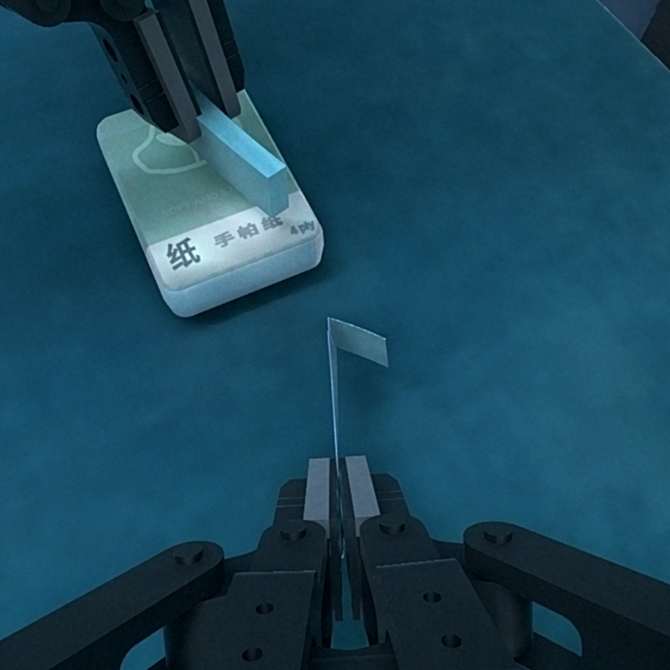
The z-distance from the camera to the folded paper note at (366, 345) is 0.171 m.
Of the pair pixel (481, 480) and pixel (668, 316), the one farther out is pixel (668, 316).
Comparing how far pixel (125, 116) and pixel (665, 41) are from the camera, the nearer is pixel (125, 116).
The camera sees pixel (307, 213) at a depth of 0.195 m.
The photo places pixel (339, 618) at a depth of 0.122 m.
The camera is separated from pixel (645, 351) by 0.196 m.
Going straight from pixel (668, 316) to pixel (339, 618) covers 0.150 m.
